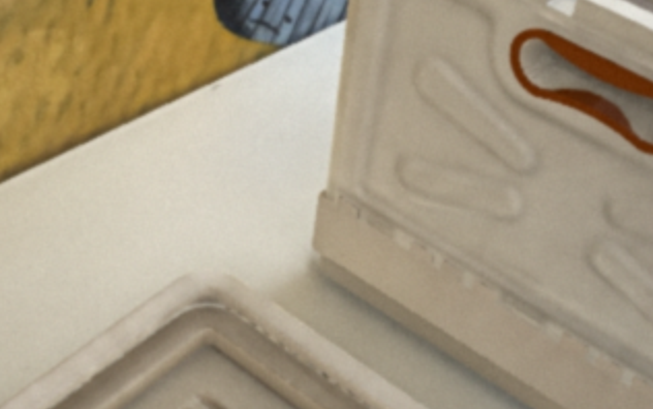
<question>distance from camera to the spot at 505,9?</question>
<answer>The range from the camera to the spot at 505,9 is 60.0 centimeters.</answer>
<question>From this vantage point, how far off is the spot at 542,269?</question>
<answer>The spot at 542,269 appears at a camera distance of 67.9 centimeters.</answer>
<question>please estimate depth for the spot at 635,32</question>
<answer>In camera coordinates, the spot at 635,32 has a depth of 56.1 centimeters.</answer>
